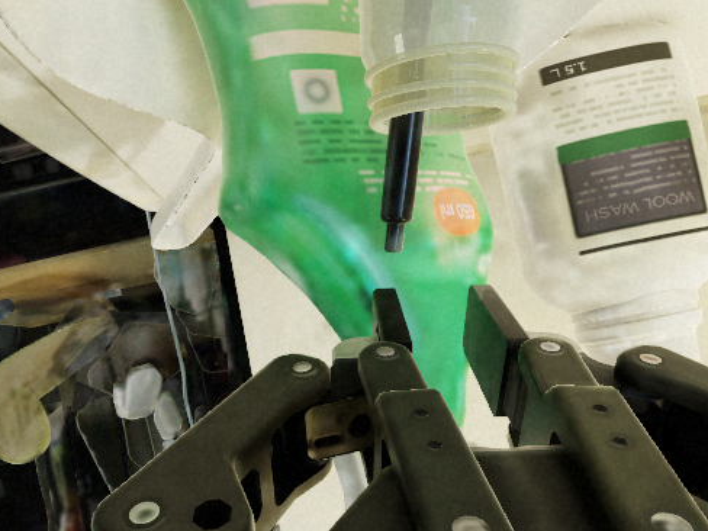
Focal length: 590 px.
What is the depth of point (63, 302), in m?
1.176
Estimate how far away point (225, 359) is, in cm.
123.4
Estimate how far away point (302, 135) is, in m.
0.194
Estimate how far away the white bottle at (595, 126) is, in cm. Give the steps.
Actual size: about 16.4 cm
Edge pixels: (574, 34), (634, 298)
Size in the image = sqrt((634 - 574)^2 + (298 - 34)^2) = 271 px
Distance = focal length * actual size / size in the image = 590 * 16.4 / 271 = 35.7 cm
